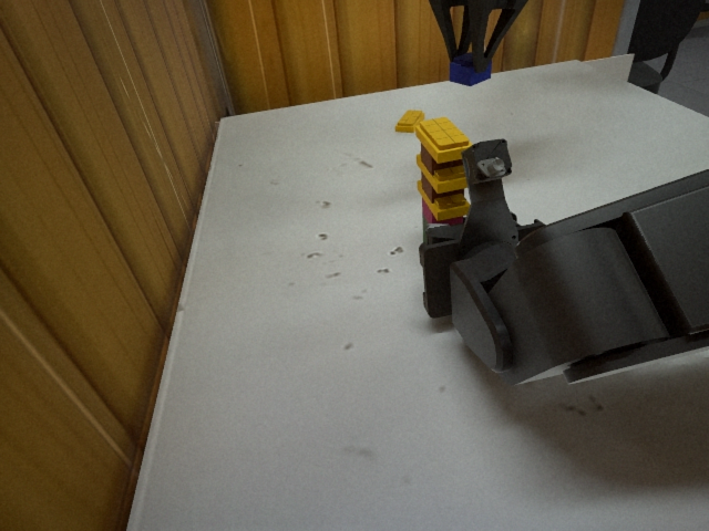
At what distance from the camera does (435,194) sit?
40.8 cm

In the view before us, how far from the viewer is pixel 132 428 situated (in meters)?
0.328

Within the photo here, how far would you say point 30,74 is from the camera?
280mm

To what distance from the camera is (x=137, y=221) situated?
0.404 m

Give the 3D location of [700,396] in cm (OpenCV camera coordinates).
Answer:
(23.9, 9.1, 30.7)

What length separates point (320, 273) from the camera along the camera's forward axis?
0.458 m

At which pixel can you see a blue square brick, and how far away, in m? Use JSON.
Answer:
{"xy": [462, 64], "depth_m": 0.472}

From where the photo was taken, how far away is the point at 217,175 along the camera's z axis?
670mm

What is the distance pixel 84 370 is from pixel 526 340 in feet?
0.883

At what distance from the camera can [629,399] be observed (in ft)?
1.019

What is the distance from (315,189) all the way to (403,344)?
30.0 centimetres

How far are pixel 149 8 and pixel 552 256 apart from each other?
59.4 cm

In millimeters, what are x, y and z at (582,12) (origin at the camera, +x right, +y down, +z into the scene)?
(477, -531, 931)

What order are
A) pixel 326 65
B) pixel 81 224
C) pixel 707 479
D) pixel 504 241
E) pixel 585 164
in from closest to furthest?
1. pixel 707 479
2. pixel 81 224
3. pixel 504 241
4. pixel 585 164
5. pixel 326 65

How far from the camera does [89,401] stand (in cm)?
28.1

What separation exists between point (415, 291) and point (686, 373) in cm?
21.4

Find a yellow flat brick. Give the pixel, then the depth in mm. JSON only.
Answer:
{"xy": [453, 208], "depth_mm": 403}

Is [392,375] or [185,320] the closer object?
[392,375]
